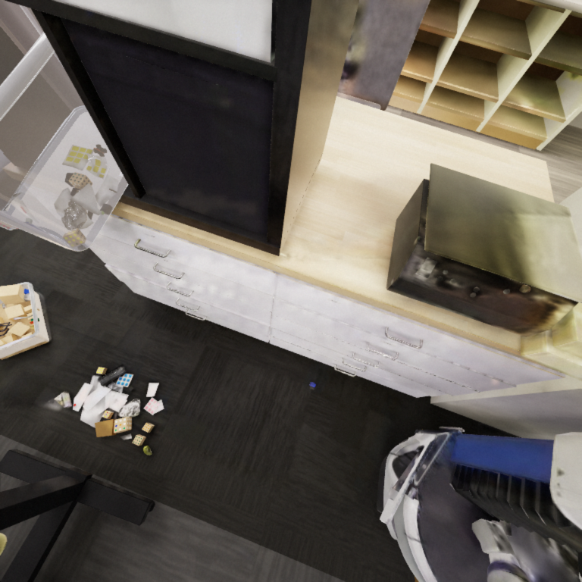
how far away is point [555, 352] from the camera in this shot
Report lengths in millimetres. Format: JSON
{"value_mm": 562}
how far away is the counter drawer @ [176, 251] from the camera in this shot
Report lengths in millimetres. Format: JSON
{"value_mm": 773}
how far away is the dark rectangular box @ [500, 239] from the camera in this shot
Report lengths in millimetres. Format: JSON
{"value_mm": 525}
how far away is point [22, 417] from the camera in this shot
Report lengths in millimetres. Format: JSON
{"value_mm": 1157}
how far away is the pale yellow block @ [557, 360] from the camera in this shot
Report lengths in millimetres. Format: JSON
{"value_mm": 573}
